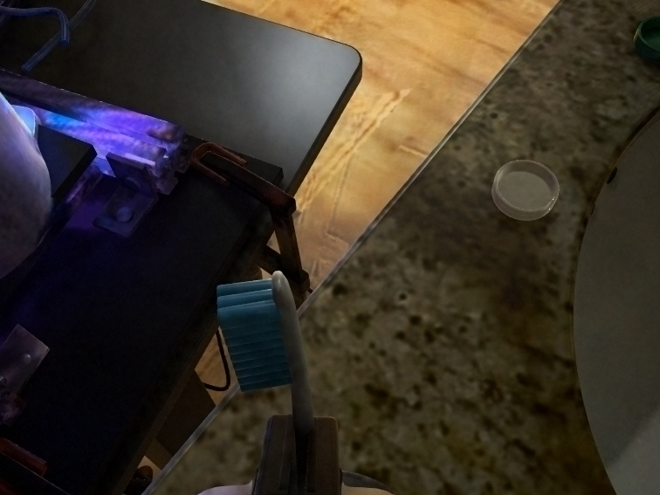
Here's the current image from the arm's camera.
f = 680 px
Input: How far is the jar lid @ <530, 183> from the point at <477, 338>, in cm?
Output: About 10.3 cm.
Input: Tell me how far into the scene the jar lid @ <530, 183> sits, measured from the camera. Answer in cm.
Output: I'd estimate 39.7 cm.
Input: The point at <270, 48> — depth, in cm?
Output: Its depth is about 62.0 cm.
